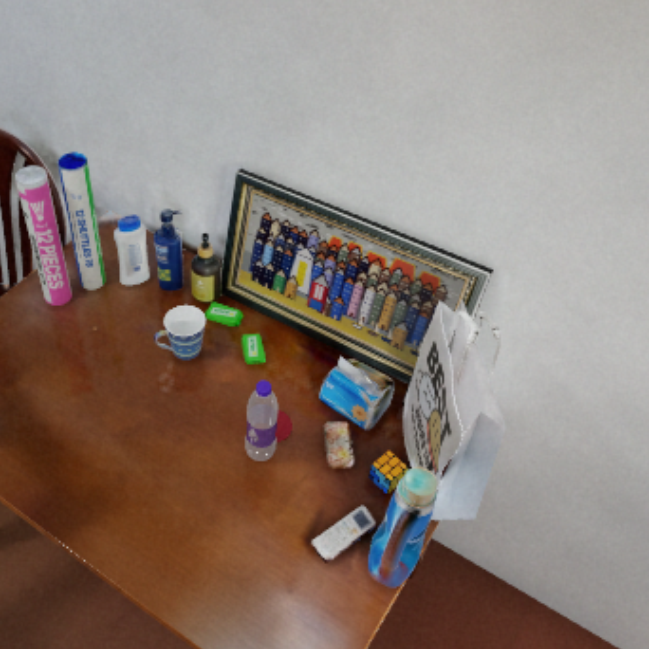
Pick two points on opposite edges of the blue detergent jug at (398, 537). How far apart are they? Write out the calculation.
Physical span ≈ 9.0 cm
Endpoints: (375, 531), (423, 545)
Apparent span = √((423 - 375)² + (545 - 531)²) = 50 px
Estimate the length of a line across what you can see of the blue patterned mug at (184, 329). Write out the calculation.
Physical span ≈ 11.8 cm
Endpoints: (172, 352), (197, 307)
Apparent span = √((197 - 172)² + (352 - 307)²) = 51 px
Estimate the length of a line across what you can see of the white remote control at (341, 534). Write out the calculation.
Physical span ≈ 13.7 cm
Endpoints: (316, 553), (370, 514)
Apparent span = √((370 - 316)² + (553 - 514)²) = 67 px
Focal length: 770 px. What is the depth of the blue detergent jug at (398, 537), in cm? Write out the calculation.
Depth = focal length · physical span / apparent span = 770 · 9.0 / 50 = 138.6 cm
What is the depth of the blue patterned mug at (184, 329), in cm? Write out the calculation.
Depth = focal length · physical span / apparent span = 770 · 11.8 / 51 = 178.2 cm
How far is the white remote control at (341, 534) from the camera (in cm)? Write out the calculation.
Depth = focal length · physical span / apparent span = 770 · 13.7 / 67 = 157.4 cm
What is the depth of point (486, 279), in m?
1.545
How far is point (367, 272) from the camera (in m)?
1.713
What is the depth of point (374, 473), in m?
1.568
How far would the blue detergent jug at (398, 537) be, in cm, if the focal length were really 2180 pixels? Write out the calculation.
Depth = focal length · physical span / apparent span = 2180 · 9.0 / 50 = 392.4 cm
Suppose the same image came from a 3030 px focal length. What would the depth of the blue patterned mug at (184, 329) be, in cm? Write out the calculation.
Depth = focal length · physical span / apparent span = 3030 · 11.8 / 51 = 701.1 cm
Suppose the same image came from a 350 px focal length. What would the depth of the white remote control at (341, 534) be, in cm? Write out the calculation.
Depth = focal length · physical span / apparent span = 350 · 13.7 / 67 = 71.6 cm
